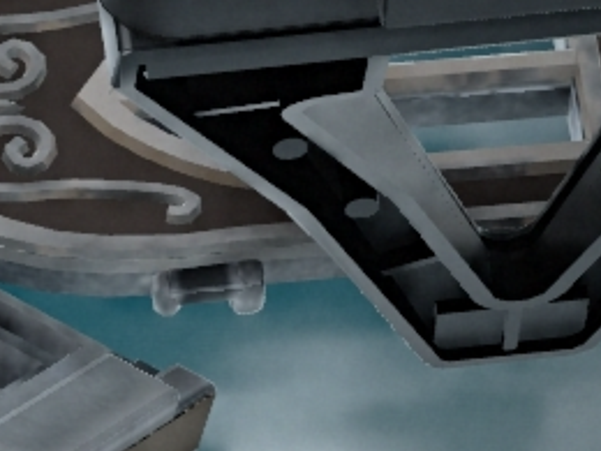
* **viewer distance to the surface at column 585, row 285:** 0.549 m
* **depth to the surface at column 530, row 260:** 0.546 m
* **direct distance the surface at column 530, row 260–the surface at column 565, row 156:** 0.017 m
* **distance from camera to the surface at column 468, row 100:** 0.567 m
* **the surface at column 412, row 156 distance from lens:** 0.529 m
